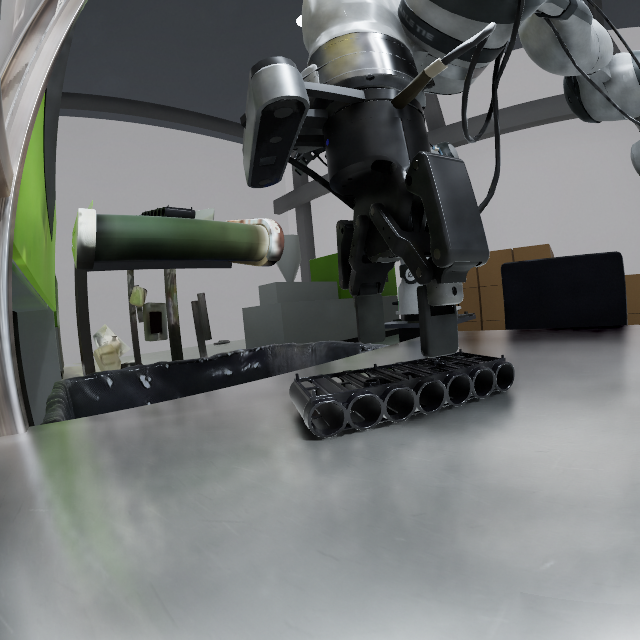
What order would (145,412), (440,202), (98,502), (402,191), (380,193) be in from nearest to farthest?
(98,502) < (440,202) < (402,191) < (380,193) < (145,412)

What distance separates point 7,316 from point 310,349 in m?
0.622

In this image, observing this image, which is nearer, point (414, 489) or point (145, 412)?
point (414, 489)

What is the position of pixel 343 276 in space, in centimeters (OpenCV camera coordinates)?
(2.0, -3.6, 26.2)

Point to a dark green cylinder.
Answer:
(132,237)

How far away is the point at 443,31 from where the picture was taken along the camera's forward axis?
0.512ft

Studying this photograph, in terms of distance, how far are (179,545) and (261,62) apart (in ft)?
0.693

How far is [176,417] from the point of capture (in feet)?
0.684

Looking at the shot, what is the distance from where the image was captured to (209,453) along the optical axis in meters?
0.147

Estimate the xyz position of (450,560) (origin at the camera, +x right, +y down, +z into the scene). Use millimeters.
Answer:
(35, 64, 62)

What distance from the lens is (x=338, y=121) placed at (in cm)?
17.7

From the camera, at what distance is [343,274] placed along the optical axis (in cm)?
26.2

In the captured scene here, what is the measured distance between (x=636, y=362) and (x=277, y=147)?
33.7 cm

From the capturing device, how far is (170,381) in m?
0.661

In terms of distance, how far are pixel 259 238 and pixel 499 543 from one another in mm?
573

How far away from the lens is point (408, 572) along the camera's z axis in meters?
0.061

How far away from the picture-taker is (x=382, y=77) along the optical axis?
0.523ft

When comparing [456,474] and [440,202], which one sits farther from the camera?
[440,202]
